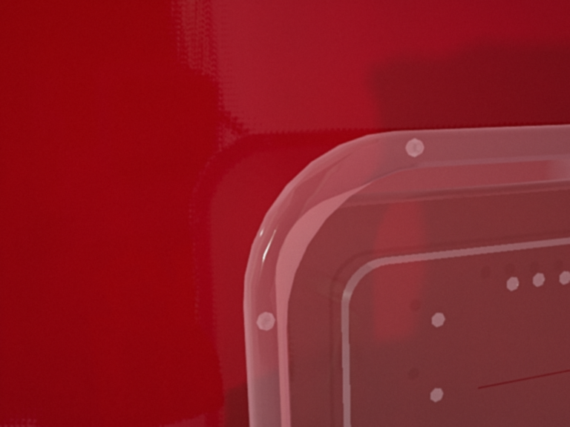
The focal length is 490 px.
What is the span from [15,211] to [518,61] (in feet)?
0.353

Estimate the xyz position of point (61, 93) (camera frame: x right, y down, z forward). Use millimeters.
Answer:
(-39, -21, 87)

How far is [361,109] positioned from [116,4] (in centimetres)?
5.0

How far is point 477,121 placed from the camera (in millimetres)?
110

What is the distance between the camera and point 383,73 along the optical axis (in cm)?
10.2

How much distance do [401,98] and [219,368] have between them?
6.8 centimetres

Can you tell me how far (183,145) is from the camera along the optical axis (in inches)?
3.68

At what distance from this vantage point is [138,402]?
9.9cm

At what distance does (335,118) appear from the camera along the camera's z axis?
0.101 metres

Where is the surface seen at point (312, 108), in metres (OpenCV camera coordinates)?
(0.005, -0.021, 0.099)

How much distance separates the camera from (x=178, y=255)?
0.096 meters

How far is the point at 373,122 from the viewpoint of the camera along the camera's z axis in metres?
0.103

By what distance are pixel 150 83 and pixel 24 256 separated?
0.039m

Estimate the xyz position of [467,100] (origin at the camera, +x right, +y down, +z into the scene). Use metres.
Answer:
(0.040, -0.025, 0.108)

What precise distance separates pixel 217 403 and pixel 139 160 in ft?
0.173

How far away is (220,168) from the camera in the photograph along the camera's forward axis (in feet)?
0.315

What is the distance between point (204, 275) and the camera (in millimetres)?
98
